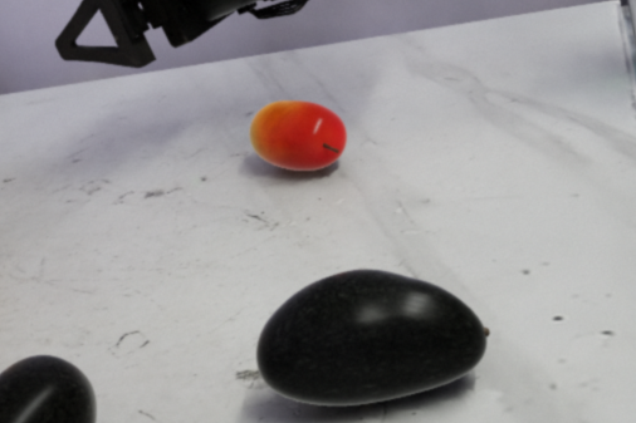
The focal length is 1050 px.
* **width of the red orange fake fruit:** 4.6 centimeters
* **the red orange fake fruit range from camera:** 68.4 centimeters
